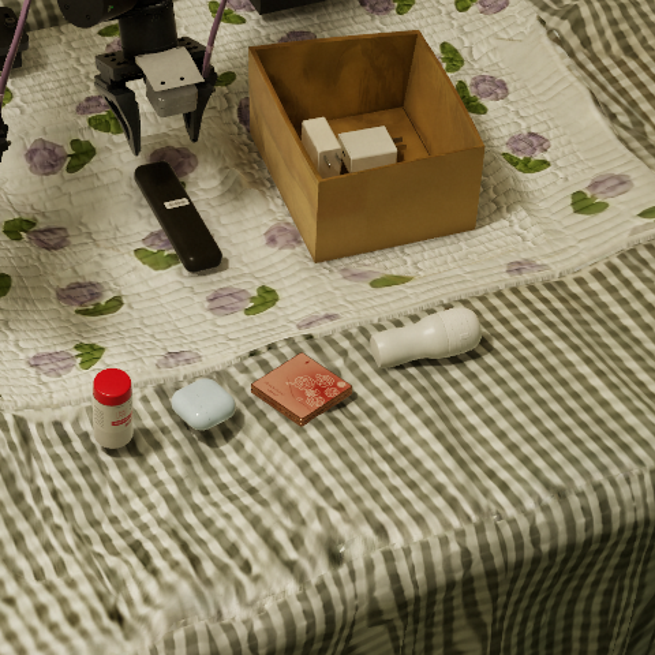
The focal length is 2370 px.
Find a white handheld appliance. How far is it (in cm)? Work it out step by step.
Position in the image: (448, 337)
Edges: (374, 357), (478, 322)
Apparent size = √((478 − 374)² + (357 − 322)²) = 110 px
Actual size ≈ 10.7 cm
Distance from the camera = focal length × actual size ÷ apparent size = 2370 × 10.7 ÷ 110 = 230.5 cm
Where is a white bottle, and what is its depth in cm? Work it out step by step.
Position in the image: (108, 418)
Edges: (92, 420), (132, 420)
Apparent size = 132 − 92 = 40 px
Actual size ≈ 3.6 cm
Distance from the camera = focal length × actual size ÷ apparent size = 2370 × 3.6 ÷ 40 = 213.3 cm
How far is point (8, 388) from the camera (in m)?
2.220
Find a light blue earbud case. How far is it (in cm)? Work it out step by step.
Position in the image: (195, 410)
Edges: (185, 386), (220, 421)
Apparent size = √((220 − 185)² + (421 − 386)²) = 49 px
Actual size ≈ 4.9 cm
Distance from the camera = focal length × actual size ÷ apparent size = 2370 × 4.9 ÷ 49 = 237.0 cm
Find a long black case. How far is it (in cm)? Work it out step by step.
Position in the image: (165, 199)
Edges: (161, 226), (194, 207)
Apparent size = √((194 − 161)² + (226 − 207)²) = 38 px
Actual size ≈ 4.1 cm
Distance from the camera = focal length × actual size ÷ apparent size = 2370 × 4.1 ÷ 38 = 255.7 cm
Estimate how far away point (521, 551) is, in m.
2.171
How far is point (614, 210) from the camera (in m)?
2.495
